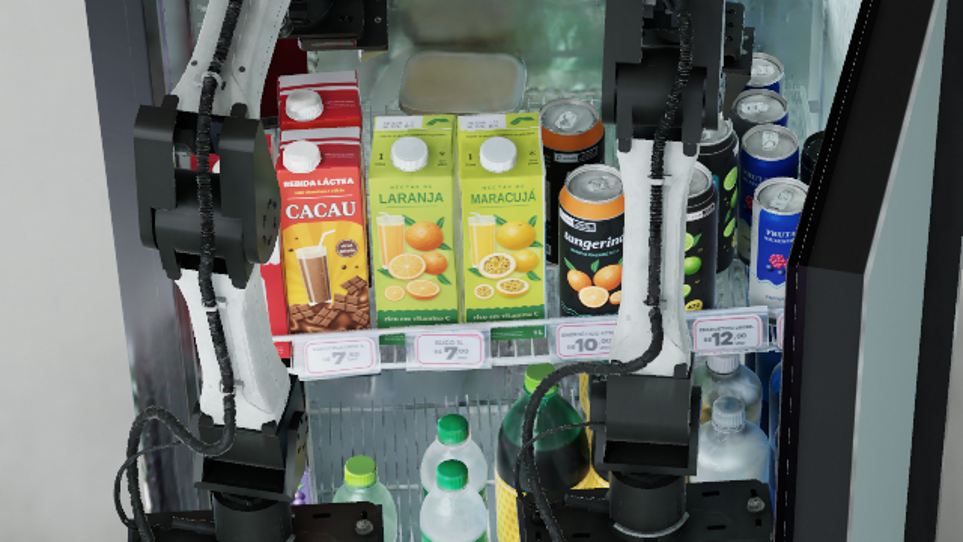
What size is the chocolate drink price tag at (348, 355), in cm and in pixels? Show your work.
Actual size ≈ 7.6 cm
Edges: (293, 359), (379, 353)
Size in the image = √((379 − 293)² + (359 − 353)²) = 86 px
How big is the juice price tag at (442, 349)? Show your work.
Actual size ≈ 7.5 cm
Edges: (406, 351), (490, 348)
Size in the image = √((490 − 406)² + (351 − 348)²) = 84 px
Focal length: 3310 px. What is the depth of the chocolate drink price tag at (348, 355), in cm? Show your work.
Depth = focal length × actual size ÷ size in the image = 3310 × 7.6 ÷ 86 = 292.5 cm
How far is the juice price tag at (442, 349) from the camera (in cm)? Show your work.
Depth = focal length × actual size ÷ size in the image = 3310 × 7.5 ÷ 84 = 295.5 cm
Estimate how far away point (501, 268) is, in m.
2.91
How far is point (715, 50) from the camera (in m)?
2.53
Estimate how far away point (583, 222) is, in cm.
287.8
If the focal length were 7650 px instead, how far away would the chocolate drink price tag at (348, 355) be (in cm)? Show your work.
Depth = focal length × actual size ÷ size in the image = 7650 × 7.6 ÷ 86 = 676.0 cm
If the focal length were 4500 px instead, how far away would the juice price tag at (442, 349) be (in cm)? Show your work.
Depth = focal length × actual size ÷ size in the image = 4500 × 7.5 ÷ 84 = 401.8 cm
